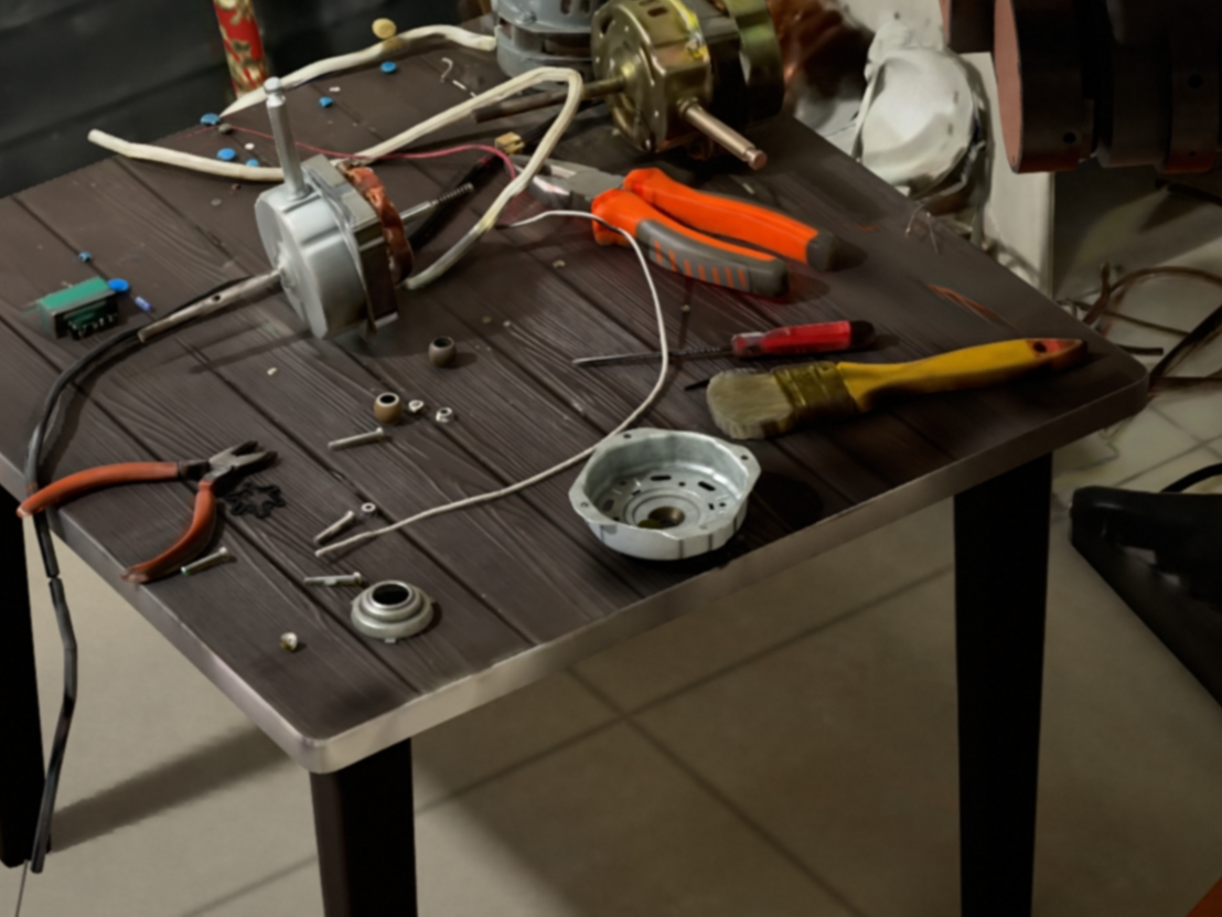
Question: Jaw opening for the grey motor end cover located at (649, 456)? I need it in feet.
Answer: 0.3 feet.

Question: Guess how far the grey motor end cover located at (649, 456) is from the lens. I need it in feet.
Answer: 9.1 feet.

